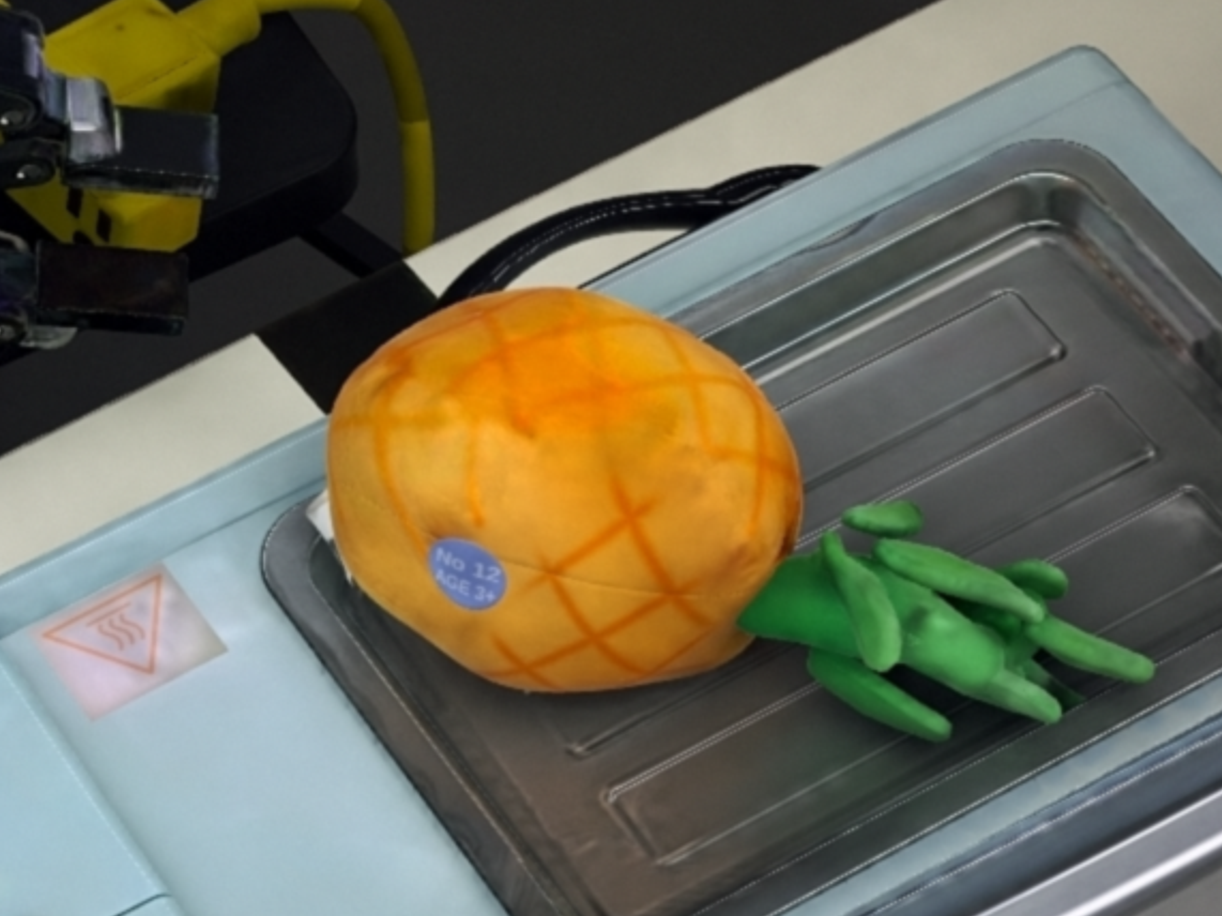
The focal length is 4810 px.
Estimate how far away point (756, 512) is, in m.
1.015
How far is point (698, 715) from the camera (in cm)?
105.6
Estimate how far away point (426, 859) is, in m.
1.029
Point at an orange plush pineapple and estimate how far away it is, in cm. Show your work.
Location: (546, 499)
Endpoints: (364, 361), (947, 738)
Apparent size = √((947 − 364)² + (738 − 361)²) = 694 px
Actual size ≈ 14.9 cm
Distance from the camera = focal length × actual size ÷ apparent size = 4810 × 14.9 ÷ 694 = 103.3 cm
